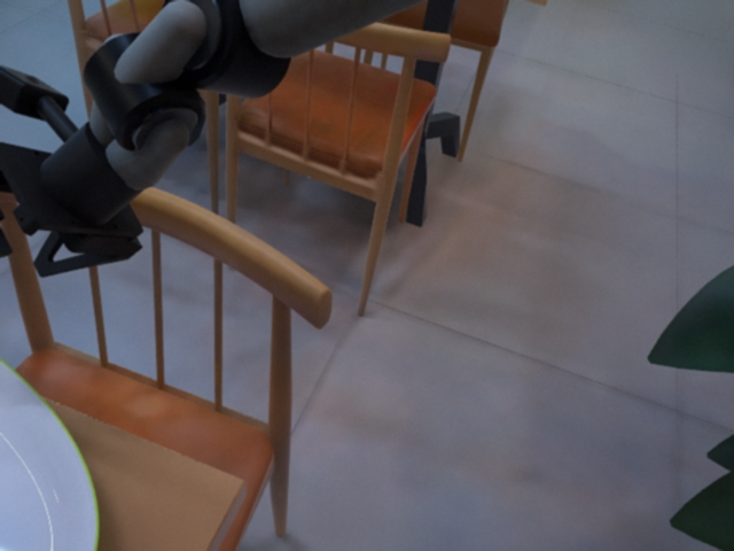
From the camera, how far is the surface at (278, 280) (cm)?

63.8 centimetres

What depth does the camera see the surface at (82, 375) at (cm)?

88.4 centimetres

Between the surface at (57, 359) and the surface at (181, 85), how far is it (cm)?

65.0 centimetres

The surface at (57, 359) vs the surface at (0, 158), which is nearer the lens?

The surface at (0, 158)

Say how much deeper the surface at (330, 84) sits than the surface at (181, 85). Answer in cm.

112.1 centimetres

